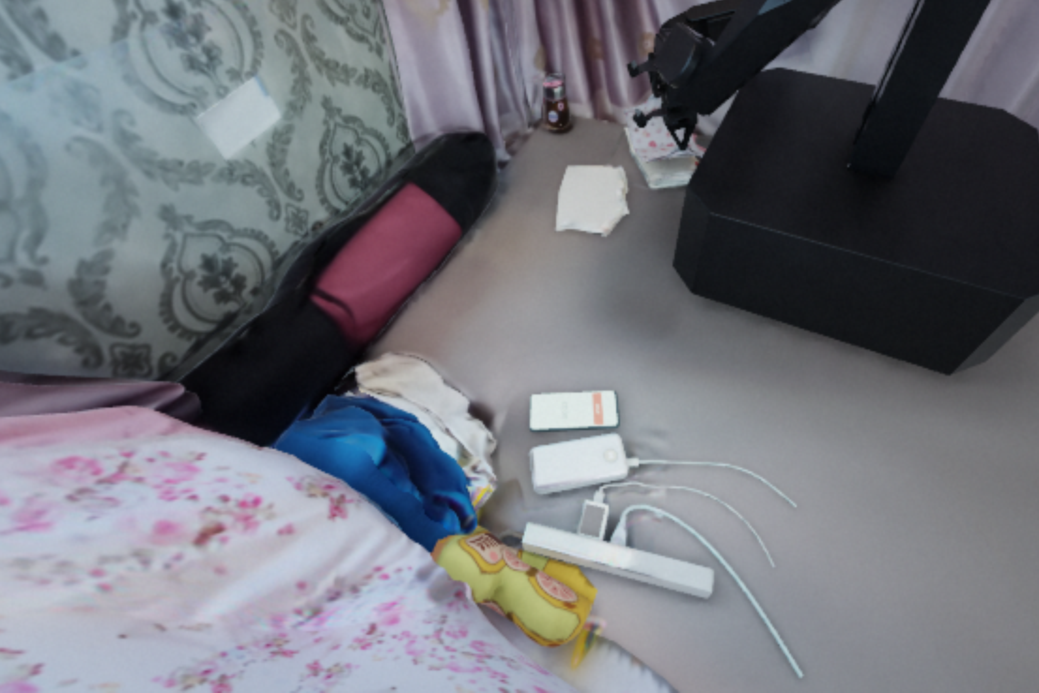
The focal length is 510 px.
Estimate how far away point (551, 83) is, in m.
1.405
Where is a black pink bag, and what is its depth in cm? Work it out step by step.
Position in the image: (361, 277)
Edges: (304, 246), (386, 325)
Apparent size = sqrt((386 - 304)**2 + (325 - 246)**2) = 114 px
Real size ~ 21.1 cm
Distance = focal length * real size / apparent size = 510 * 21.1 / 114 = 94.4 cm
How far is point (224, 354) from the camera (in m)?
0.823
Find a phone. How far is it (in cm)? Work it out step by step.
Position in the image: (566, 404)
Edges: (529, 413), (617, 409)
Apparent size = sqrt((617 - 529)**2 + (413 - 409)**2) = 88 px
Real size ~ 15.3 cm
Distance = focal length * real size / apparent size = 510 * 15.3 / 88 = 88.7 cm
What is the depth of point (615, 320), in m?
1.045
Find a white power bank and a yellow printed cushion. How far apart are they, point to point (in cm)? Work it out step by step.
White power bank: pixel (562, 462), depth ~ 80.9 cm
Yellow printed cushion: pixel (481, 564), depth ~ 65.2 cm
Difference across the image ~ 12.8 cm
Depth difference = 80.9 - 65.2 = 15.7 cm
Straight-line distance = sqrt(difference across the image**2 + depth difference**2) = sqrt(12.8**2 + 15.7**2) = 20.3 cm
